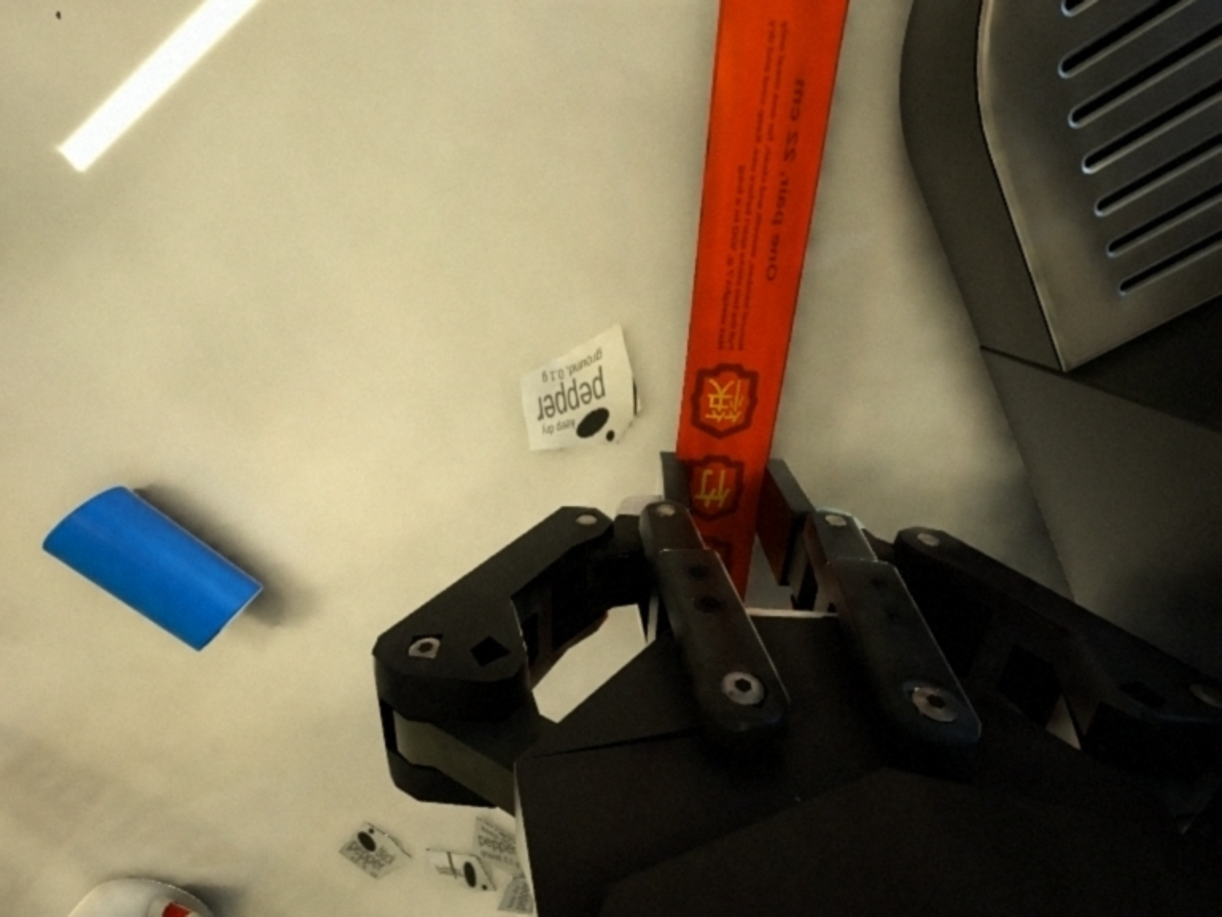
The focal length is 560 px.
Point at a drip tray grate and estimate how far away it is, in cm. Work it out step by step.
Pixel: (1025, 94)
Edge pixels: (1001, 186), (1217, 186)
Apparent size = 1217 - 1001 = 216 px
Actual size ≈ 4.8 cm
Depth = focal length * actual size / apparent size = 560 * 4.8 / 216 = 12.4 cm
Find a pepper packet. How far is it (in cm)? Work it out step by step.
Pixel: (581, 405)
Edge pixels: (523, 406), (633, 378)
Apparent size = sqrt((633 - 523)^2 + (406 - 378)^2) = 114 px
Actual size ≈ 3.8 cm
Depth = focal length * actual size / apparent size = 560 * 3.8 / 114 = 18.7 cm
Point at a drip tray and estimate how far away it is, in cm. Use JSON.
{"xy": [1007, 282], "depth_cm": 14.7}
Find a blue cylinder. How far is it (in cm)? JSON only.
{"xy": [134, 545], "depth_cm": 19.2}
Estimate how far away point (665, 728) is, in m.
0.076
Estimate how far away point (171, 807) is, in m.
0.278
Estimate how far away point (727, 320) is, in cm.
14.7
